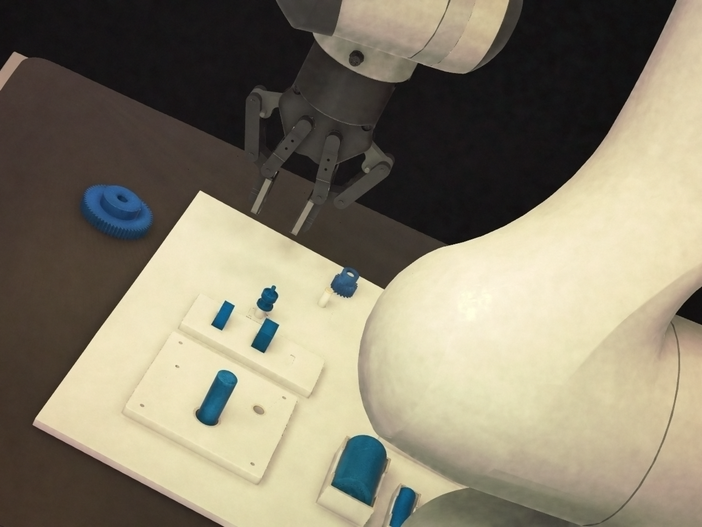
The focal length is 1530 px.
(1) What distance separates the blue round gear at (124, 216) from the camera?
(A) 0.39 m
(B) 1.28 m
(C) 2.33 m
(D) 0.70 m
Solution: B
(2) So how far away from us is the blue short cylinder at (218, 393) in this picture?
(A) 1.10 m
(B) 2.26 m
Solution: A
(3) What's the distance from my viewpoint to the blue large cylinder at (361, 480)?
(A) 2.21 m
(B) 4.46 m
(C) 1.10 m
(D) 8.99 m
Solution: C
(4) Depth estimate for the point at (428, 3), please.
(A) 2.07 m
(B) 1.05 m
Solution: B
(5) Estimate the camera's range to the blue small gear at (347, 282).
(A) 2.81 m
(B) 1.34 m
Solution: B
